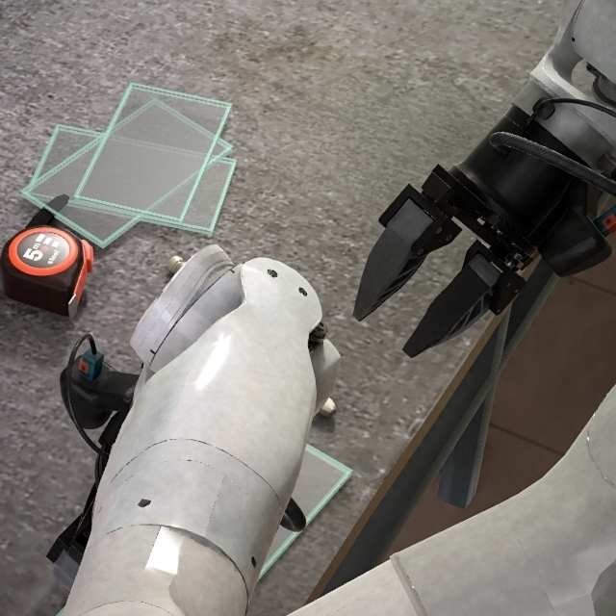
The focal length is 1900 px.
the point at x=603, y=381 depth estimate: 244 centimeters
the point at x=374, y=1 depth estimate: 169 centimeters
the point at x=367, y=125 depth estimate: 157 centimeters
